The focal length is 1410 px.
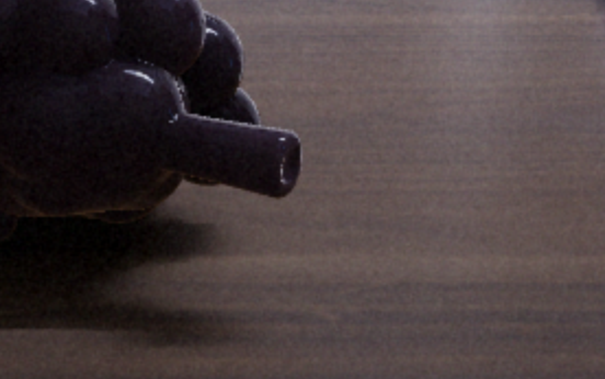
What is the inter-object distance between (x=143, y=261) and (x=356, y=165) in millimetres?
72

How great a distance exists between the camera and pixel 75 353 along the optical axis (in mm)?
253

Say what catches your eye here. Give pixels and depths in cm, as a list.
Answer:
- dark purple grapes (77,66): 25.9 cm

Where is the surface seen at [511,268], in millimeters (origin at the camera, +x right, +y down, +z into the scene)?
(43, 16, 293)

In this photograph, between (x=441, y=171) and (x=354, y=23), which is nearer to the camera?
(x=441, y=171)

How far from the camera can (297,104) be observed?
1.242ft

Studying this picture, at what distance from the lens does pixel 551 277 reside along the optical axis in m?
0.290

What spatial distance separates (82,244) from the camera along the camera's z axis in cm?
29.5

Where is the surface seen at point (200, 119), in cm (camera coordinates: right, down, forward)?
(-1.9, -1.3, 26.4)

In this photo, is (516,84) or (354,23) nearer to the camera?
(516,84)

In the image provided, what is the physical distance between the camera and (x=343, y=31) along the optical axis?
44.0 cm

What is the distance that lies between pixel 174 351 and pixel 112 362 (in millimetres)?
12

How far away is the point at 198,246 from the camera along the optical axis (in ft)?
0.972

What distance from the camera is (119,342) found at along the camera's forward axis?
257 millimetres

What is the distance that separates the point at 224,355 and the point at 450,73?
0.570 feet

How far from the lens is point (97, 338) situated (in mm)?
259
